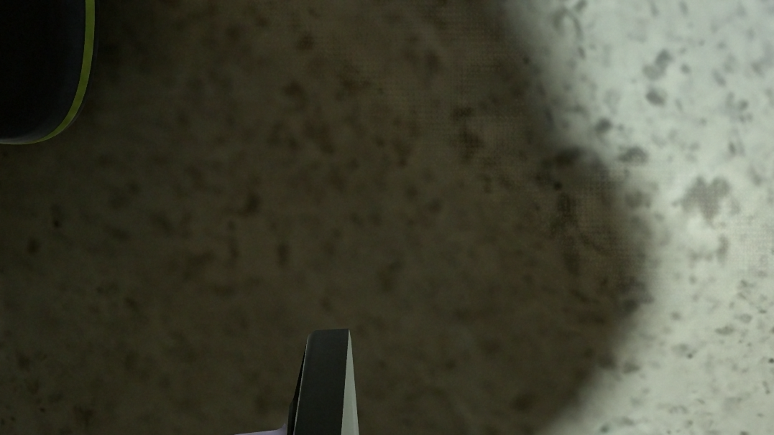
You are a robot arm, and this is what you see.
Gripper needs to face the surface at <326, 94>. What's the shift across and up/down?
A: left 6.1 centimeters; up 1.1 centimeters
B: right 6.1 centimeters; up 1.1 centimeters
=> A
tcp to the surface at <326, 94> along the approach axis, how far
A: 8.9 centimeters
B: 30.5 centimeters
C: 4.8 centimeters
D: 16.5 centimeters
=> D
